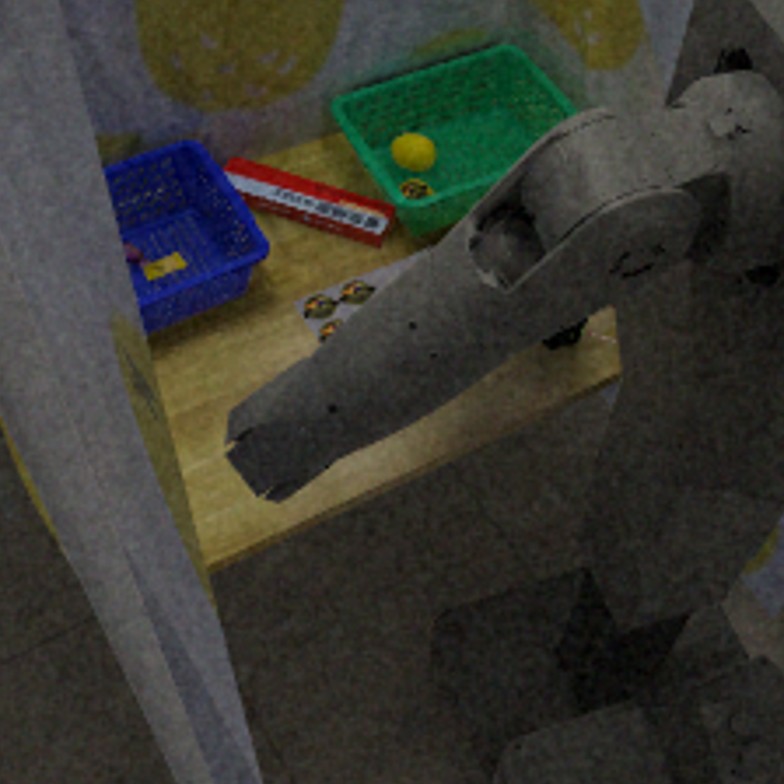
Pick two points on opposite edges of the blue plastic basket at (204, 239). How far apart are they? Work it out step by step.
Physical span ≈ 25.4 cm
Opposite edges: (155, 151), (214, 307)
Apparent span = √((214 - 155)² + (307 - 151)²) = 167 px
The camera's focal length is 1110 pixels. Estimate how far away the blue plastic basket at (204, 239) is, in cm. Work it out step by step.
Depth = focal length × physical span / apparent span = 1110 × 25.4 / 167 = 168.8 cm
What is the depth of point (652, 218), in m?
0.807
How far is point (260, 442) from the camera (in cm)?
104.8
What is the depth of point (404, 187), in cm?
169.6
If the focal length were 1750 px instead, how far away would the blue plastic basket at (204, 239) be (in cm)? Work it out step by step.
Depth = focal length × physical span / apparent span = 1750 × 25.4 / 167 = 266.2 cm
